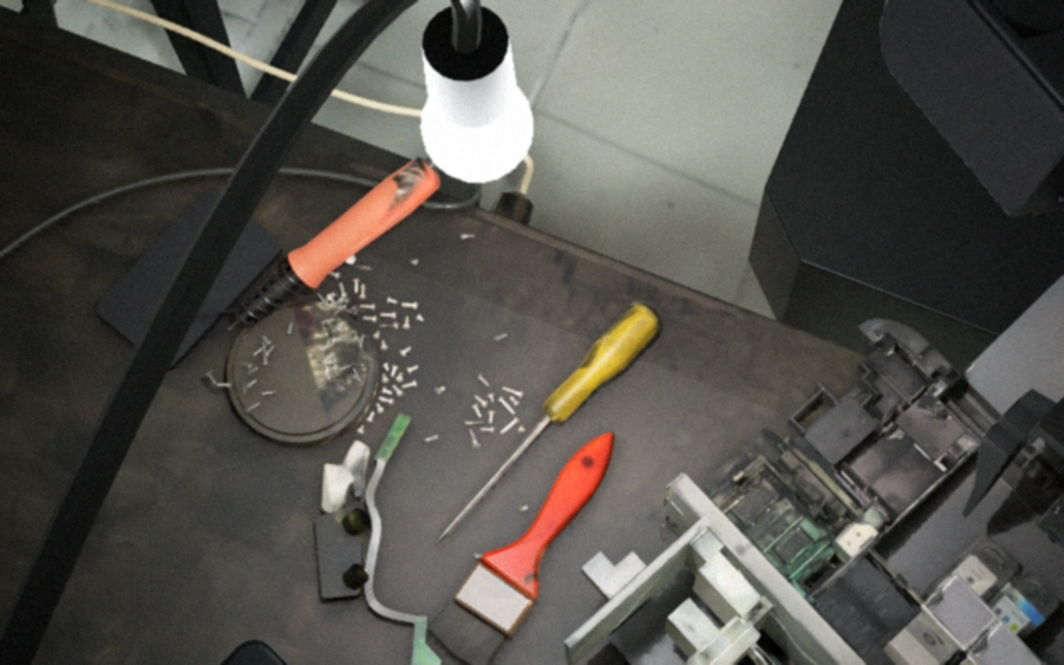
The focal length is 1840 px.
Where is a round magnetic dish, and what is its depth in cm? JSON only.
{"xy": [277, 384], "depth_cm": 128.6}
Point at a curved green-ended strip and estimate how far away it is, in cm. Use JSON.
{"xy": [423, 655], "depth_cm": 122.9}
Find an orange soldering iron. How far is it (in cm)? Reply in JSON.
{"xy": [366, 225], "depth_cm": 125.1}
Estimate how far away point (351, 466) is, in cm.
127.2
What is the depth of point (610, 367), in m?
1.279
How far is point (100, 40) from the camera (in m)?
2.210
